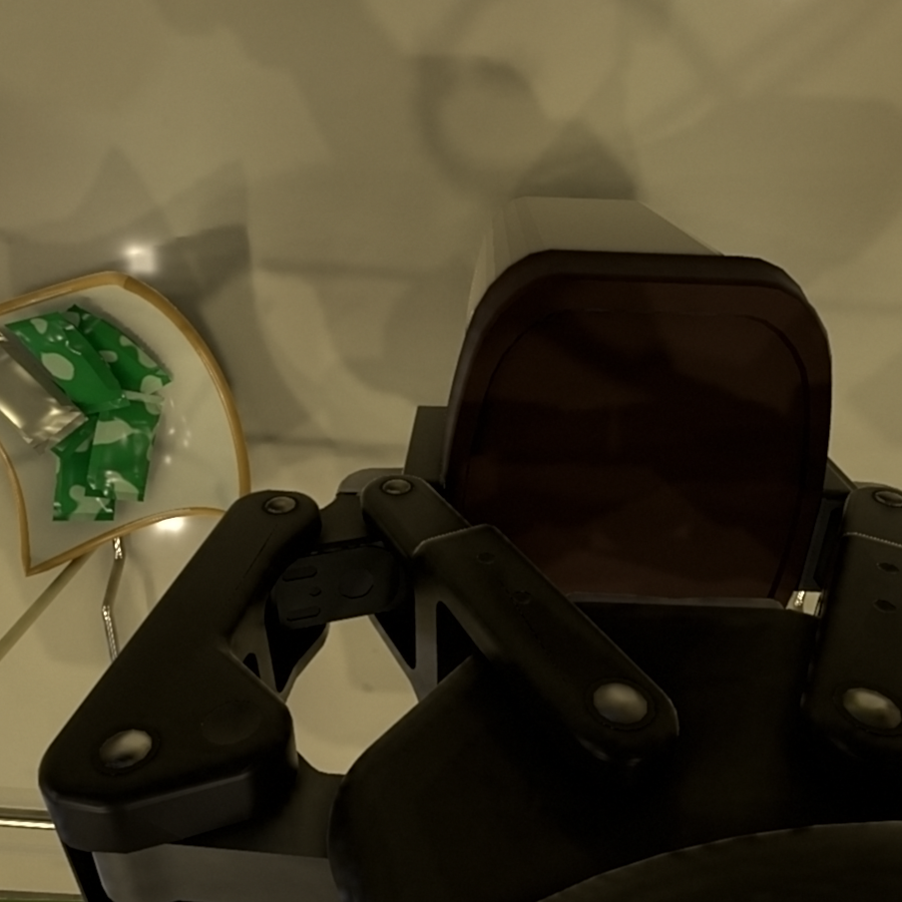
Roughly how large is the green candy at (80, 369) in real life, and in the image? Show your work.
True size ~ 3.8 cm
Endpoints: (33, 317), (114, 408)
Apparent size = sqrt((114 - 33)**2 + (408 - 317)**2) = 122 px
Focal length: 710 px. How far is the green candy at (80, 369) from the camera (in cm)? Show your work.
Depth = focal length * true size / apparent size = 710 * 3.8 / 122 = 22.1 cm
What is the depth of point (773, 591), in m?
0.14
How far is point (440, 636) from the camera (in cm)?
10.0
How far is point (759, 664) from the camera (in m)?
0.09
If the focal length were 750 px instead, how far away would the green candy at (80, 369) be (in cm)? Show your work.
Depth = focal length * true size / apparent size = 750 * 3.8 / 122 = 23.4 cm
